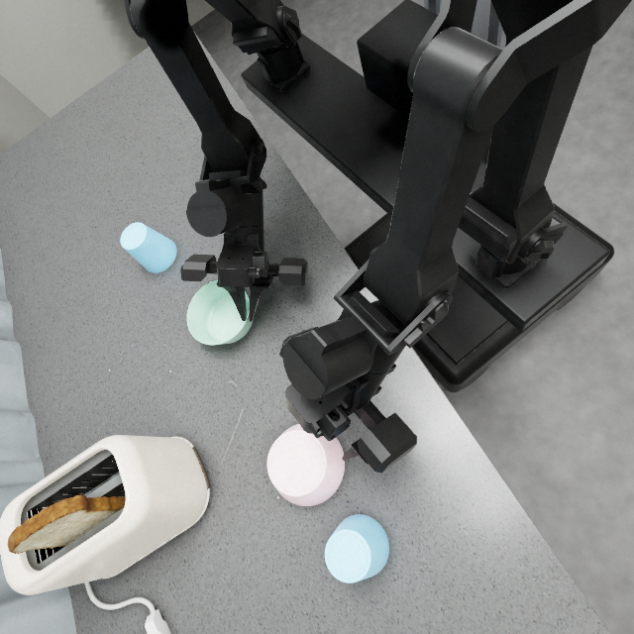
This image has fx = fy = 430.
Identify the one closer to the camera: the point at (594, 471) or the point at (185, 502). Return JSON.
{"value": "point at (185, 502)"}

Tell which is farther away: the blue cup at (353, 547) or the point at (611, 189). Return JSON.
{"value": "point at (611, 189)"}

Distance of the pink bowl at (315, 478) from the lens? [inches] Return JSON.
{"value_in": 22.4}

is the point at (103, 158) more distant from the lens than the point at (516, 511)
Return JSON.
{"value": true}

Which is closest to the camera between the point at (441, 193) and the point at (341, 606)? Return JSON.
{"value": "point at (441, 193)"}

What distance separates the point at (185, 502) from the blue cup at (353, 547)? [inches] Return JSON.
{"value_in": 9.5}

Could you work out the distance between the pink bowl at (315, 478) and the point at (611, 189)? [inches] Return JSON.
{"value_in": 57.1}

